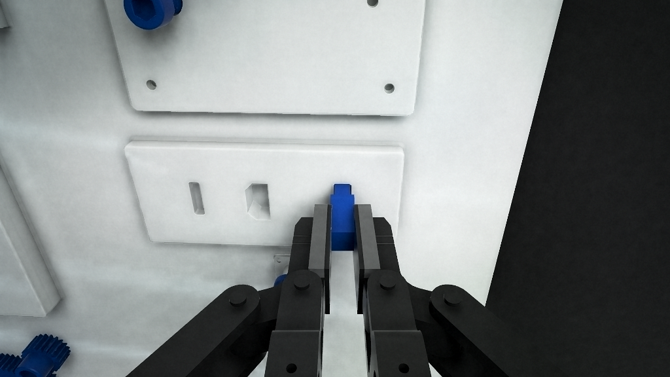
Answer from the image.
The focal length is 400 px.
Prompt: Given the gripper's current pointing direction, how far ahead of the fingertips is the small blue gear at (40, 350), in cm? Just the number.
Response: 1.9

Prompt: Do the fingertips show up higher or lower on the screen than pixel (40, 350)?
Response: higher

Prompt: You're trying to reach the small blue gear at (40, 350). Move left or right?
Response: left

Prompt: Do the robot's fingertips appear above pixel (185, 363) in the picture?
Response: yes

